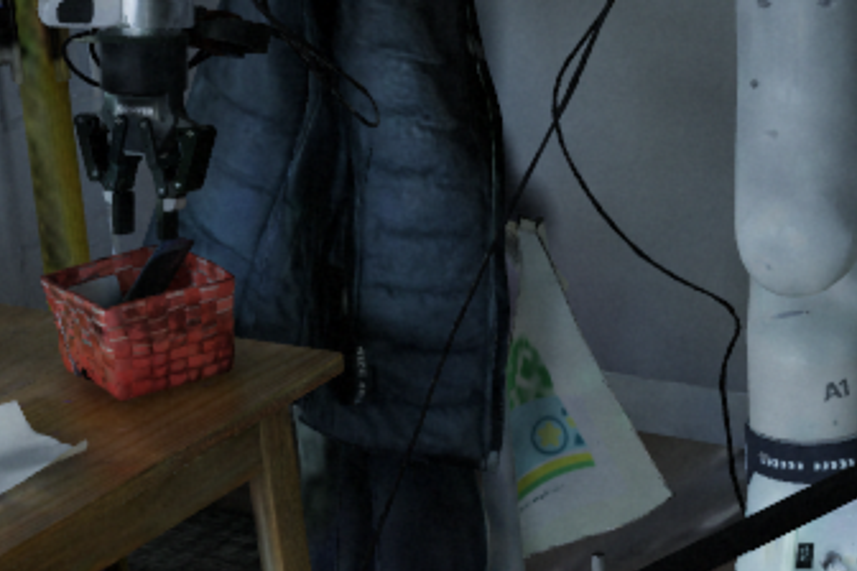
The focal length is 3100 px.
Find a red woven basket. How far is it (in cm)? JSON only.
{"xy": [110, 350], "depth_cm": 261.2}
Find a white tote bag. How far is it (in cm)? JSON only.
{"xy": [567, 455], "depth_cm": 330.9}
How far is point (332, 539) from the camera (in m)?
3.29
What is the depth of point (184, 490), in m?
2.61
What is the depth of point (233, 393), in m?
2.65
